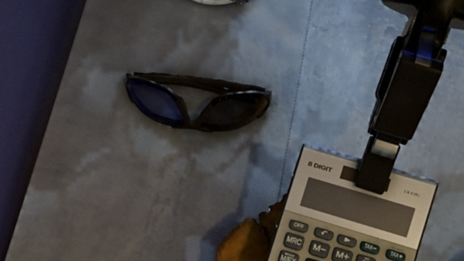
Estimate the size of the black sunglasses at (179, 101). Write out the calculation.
True span ≈ 13.0 cm
Edges: (127, 95), (265, 112)
Span in the image = sqrt((265 - 127)^2 + (112 - 95)^2) = 139 px
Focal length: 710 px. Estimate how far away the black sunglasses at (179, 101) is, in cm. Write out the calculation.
Depth = focal length * true span / span in the image = 710 * 13.0 / 139 = 66.4 cm
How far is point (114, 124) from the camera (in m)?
0.660
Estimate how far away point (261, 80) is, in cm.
68.0
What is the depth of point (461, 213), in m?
0.633
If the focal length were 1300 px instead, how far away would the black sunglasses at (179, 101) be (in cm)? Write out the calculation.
Depth = focal length * true span / span in the image = 1300 * 13.0 / 139 = 121.6 cm
